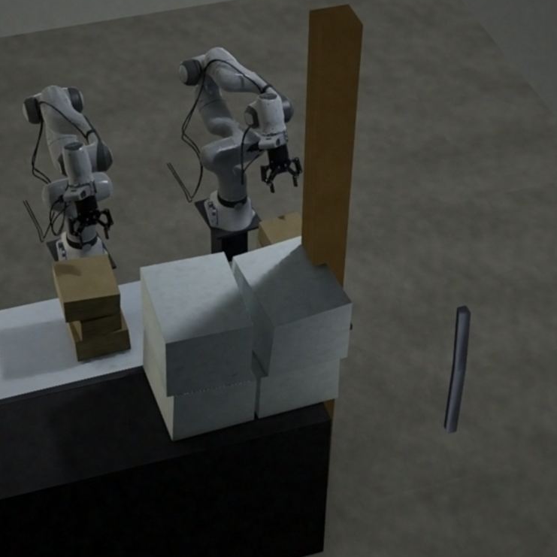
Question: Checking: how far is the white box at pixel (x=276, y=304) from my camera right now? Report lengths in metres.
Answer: around 4.52 meters

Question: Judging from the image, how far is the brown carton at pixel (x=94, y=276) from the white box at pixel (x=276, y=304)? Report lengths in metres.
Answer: around 0.71 meters

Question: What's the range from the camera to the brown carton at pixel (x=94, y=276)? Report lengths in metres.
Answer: around 4.84 meters

